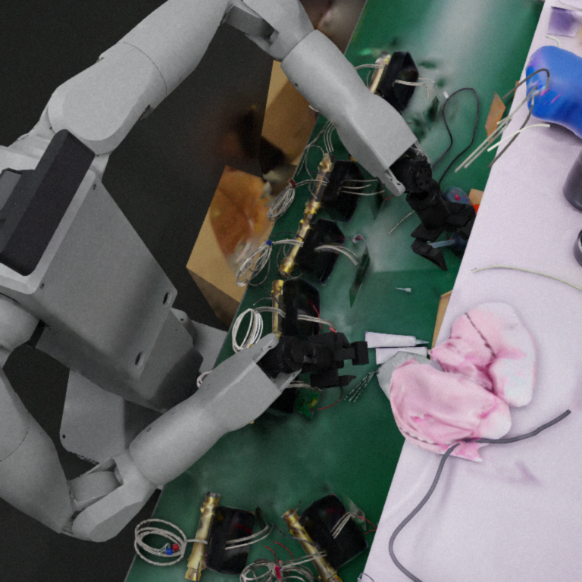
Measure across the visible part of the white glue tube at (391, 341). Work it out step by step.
True span ≈ 11.2 cm
Edge pixels: (365, 339), (415, 344)
Span in the image = sqrt((415 - 365)^2 + (344 - 339)^2) = 50 px
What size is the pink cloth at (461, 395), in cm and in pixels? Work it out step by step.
True span ≈ 23.4 cm
Edge pixels: (407, 439), (533, 339)
Span in the image = sqrt((533 - 407)^2 + (439 - 339)^2) = 161 px
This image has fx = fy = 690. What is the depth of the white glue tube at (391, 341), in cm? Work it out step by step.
Depth = focal length * true span / span in the image = 690 * 11.2 / 50 = 154.6 cm
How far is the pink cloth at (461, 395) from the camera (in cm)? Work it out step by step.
Depth = focal length * true span / span in the image = 690 * 23.4 / 161 = 100.3 cm
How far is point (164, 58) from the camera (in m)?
1.110
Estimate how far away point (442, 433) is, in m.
0.964
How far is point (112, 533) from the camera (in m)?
1.225
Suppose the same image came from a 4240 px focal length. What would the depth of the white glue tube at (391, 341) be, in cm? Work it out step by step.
Depth = focal length * true span / span in the image = 4240 * 11.2 / 50 = 949.8 cm
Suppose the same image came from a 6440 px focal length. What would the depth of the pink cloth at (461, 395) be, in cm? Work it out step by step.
Depth = focal length * true span / span in the image = 6440 * 23.4 / 161 = 936.0 cm
